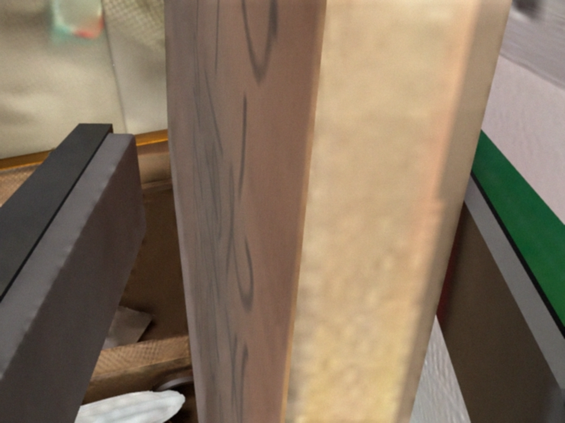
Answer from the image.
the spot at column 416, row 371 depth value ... 6.7 centimeters.
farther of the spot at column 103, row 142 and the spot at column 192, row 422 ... The spot at column 192, row 422.
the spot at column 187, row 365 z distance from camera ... 27.9 centimeters.
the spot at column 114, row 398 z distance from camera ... 26.8 centimeters.
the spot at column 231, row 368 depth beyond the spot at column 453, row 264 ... 5.1 centimeters.
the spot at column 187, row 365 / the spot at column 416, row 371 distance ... 22.6 centimeters.
